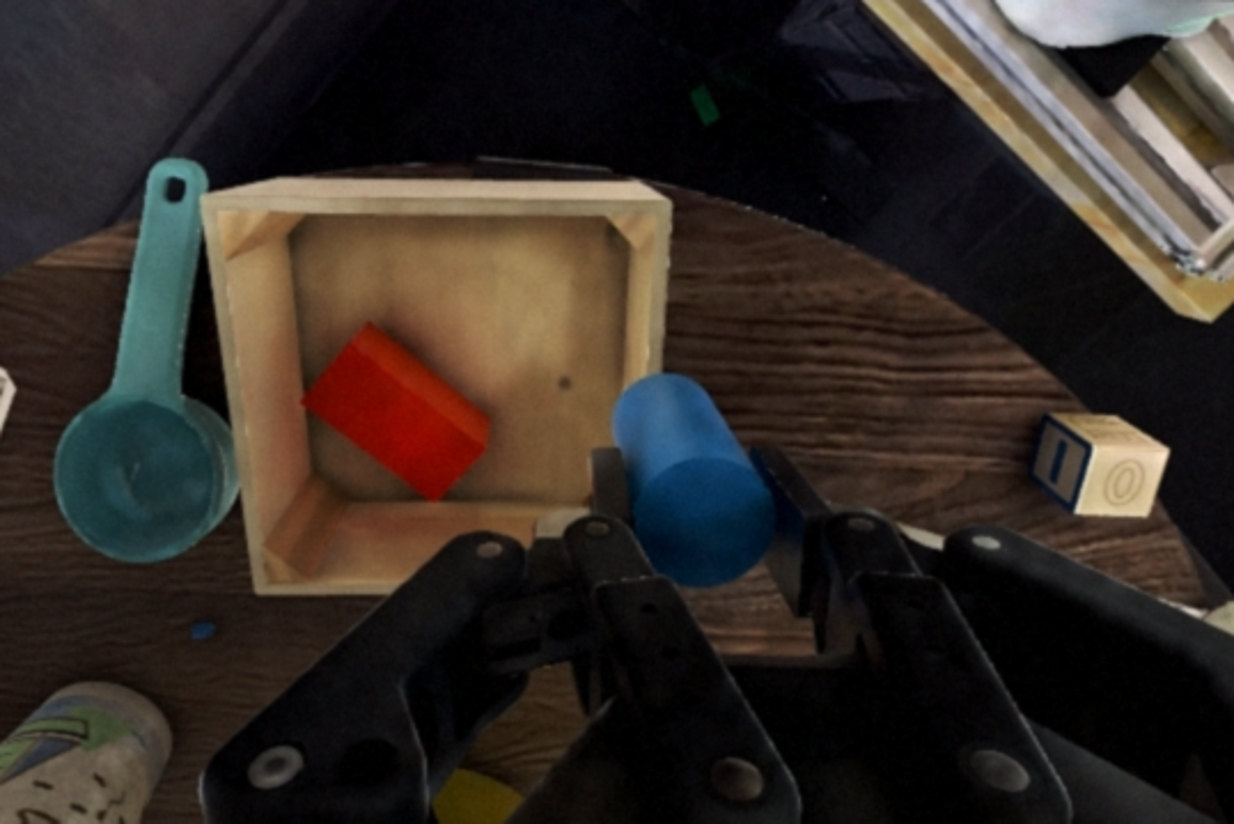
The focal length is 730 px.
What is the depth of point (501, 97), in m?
1.211
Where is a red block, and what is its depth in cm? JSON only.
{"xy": [391, 405], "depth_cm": 24.9}
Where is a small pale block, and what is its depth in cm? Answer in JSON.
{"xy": [1067, 448], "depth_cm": 28.4}
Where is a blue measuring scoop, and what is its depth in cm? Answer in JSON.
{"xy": [150, 441], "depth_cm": 28.6}
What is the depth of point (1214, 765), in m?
0.083
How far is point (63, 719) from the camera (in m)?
0.300
